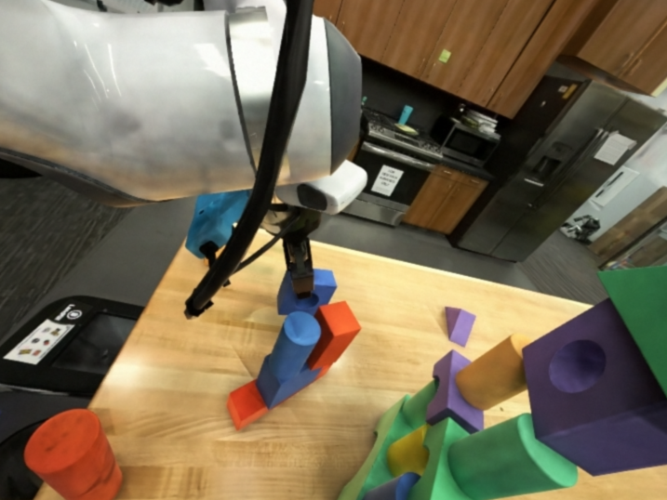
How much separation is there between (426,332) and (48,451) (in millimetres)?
569

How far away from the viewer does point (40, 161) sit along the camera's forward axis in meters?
0.107

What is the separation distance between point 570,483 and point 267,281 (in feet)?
1.544

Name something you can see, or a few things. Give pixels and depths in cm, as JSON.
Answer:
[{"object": "orange cylinder", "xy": [492, 382], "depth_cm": 24.3}, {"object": "blue block", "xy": [289, 349], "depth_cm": 25.3}, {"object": "red cylinder", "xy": [65, 442], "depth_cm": 17.2}, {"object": "green cylinder", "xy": [520, 469], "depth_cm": 16.8}]

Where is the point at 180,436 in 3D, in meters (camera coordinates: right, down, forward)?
(-0.183, 0.222, 0.312)

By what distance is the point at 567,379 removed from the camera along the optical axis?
0.626 feet

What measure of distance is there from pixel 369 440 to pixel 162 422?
0.899 ft

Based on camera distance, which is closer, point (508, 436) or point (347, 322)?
point (508, 436)

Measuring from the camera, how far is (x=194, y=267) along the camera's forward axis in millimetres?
499

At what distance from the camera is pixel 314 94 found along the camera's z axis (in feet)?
0.428

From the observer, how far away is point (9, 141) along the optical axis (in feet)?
0.272

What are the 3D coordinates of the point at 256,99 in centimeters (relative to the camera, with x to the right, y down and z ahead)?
(-3.8, -7.2, 12.6)

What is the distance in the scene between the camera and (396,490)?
0.724 ft

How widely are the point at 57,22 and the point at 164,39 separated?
37 mm

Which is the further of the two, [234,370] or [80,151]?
[234,370]

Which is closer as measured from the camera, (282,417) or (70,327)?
(282,417)

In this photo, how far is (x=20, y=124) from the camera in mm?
80

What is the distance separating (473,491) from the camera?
196 millimetres
